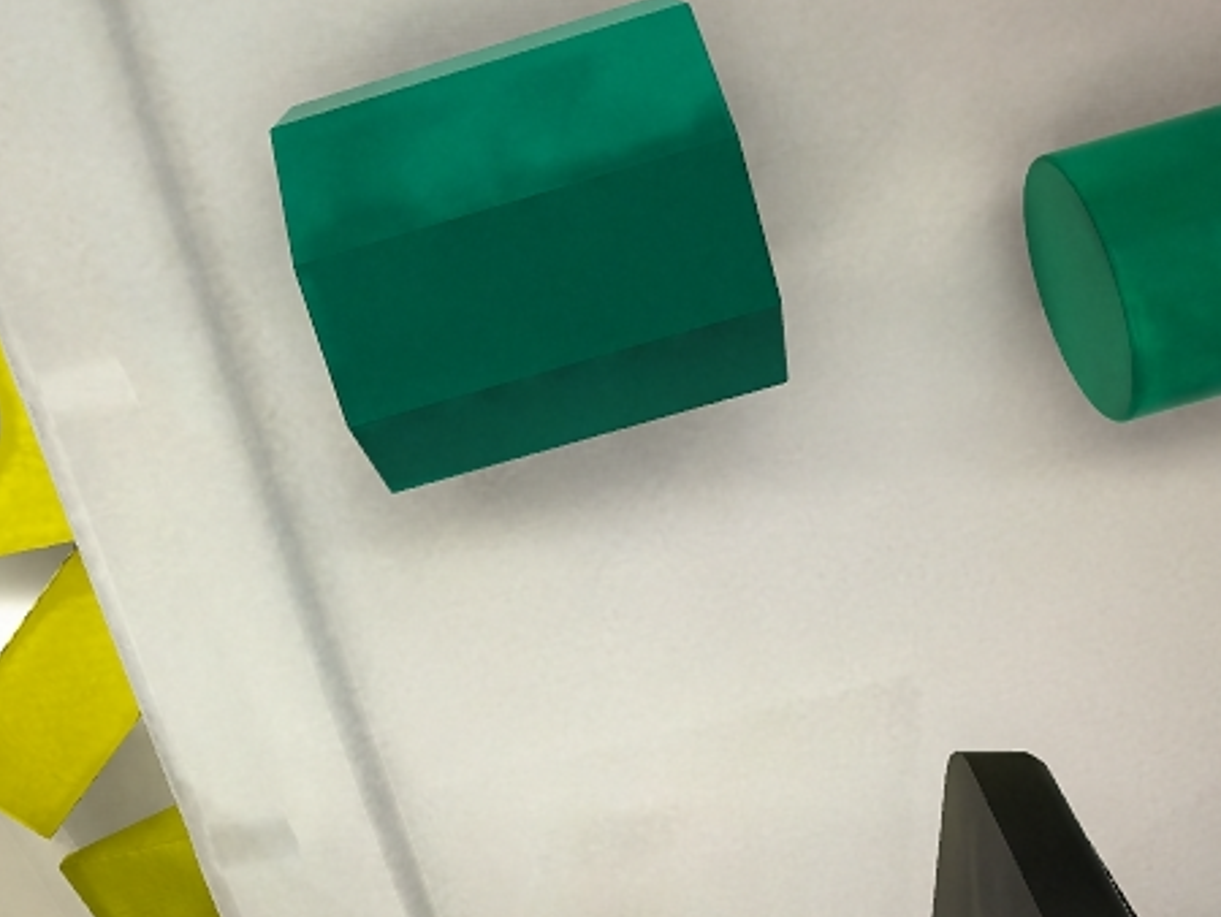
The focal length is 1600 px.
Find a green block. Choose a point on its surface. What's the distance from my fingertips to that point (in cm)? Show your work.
Where the fingertips would meet: pixel (467, 789), depth ≈ 13.4 cm
Green block: pixel (611, 269), depth ≈ 13.8 cm
Forward = object depth - fingertip depth = 13.8 - 13.4 = 0.4 cm
Right of the fingertips ≈ 1.2 cm
Down from the fingertips ≈ -4.4 cm
Total distance = √(forward² + right² + down²) = √(0.4² + 1.2² + (-4.4)²) = 4.6 cm
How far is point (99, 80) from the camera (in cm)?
17.2
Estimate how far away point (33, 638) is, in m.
0.31
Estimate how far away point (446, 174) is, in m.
0.14
